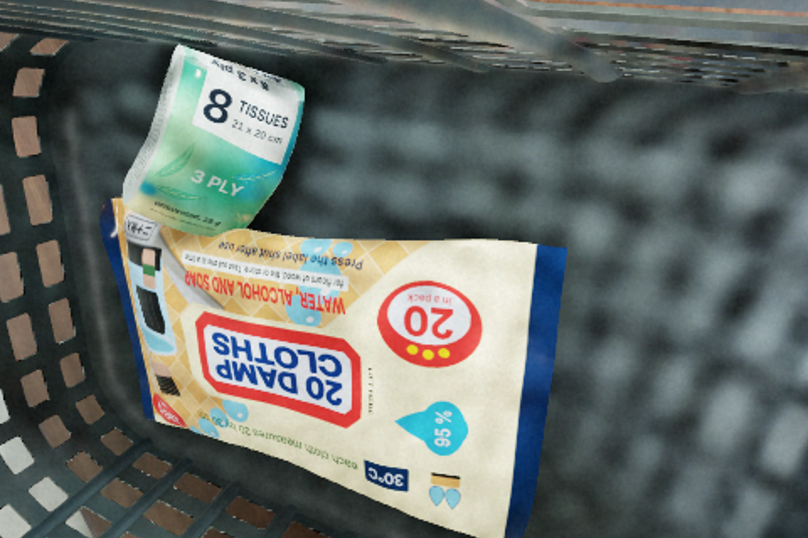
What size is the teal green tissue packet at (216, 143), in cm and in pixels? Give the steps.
Real size ≈ 7.1 cm
Edge pixels: (183, 231), (246, 67)
Size in pixels = sqrt((246 - 183)^2 + (231 - 67)^2) = 176 px
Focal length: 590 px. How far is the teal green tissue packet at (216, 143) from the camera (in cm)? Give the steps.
Distance from the camera = focal length * real size / size in pixels = 590 * 7.1 / 176 = 23.8 cm
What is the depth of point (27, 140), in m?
0.36
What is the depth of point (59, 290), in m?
0.32
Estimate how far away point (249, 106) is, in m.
0.21
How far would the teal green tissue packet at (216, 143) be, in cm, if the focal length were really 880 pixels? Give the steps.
Distance from the camera = focal length * real size / size in pixels = 880 * 7.1 / 176 = 35.5 cm
